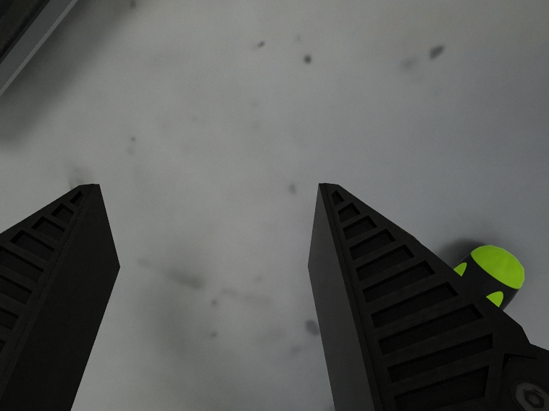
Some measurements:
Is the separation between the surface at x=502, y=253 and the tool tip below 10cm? Nope
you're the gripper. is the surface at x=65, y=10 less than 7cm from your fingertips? Nope
